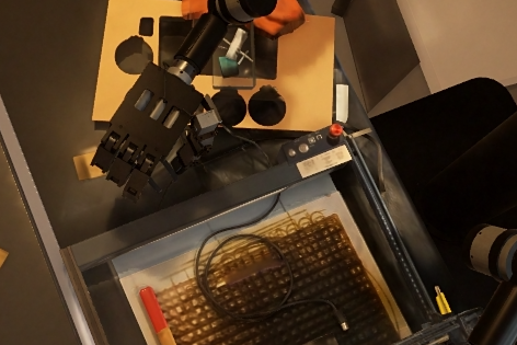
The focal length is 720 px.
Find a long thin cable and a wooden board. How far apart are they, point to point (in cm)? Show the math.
Long thin cable: at (340, 317), depth ~ 128.9 cm
Wooden board: at (310, 95), depth ~ 136.6 cm
Difference in the image plane ~ 40.8 cm
Depth difference = 136.6 - 128.9 = 7.7 cm
Straight-line distance = sqrt(difference in the image plane**2 + depth difference**2) = sqrt(40.8**2 + 7.7**2) = 41.5 cm
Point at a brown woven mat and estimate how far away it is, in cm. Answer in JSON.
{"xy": [325, 256], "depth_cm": 132.7}
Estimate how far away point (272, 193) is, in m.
1.320
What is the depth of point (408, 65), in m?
2.327
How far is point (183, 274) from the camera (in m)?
1.292
